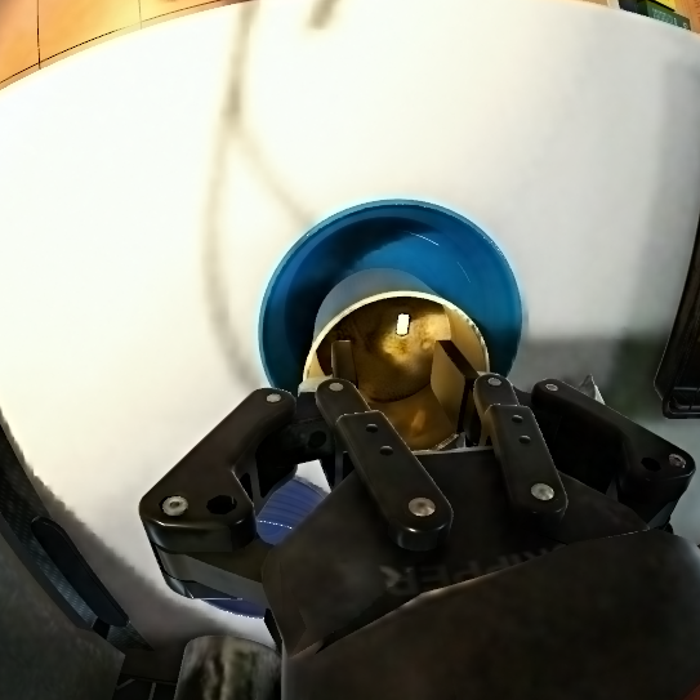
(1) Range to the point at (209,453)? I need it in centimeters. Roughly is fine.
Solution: 9
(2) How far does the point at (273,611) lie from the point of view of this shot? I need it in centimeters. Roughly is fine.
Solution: 6
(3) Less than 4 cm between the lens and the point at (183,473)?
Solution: Nope.
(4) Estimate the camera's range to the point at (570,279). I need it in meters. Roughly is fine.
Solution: 0.22
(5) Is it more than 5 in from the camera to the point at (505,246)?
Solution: Yep.
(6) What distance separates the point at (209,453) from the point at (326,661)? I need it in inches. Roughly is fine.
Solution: 2
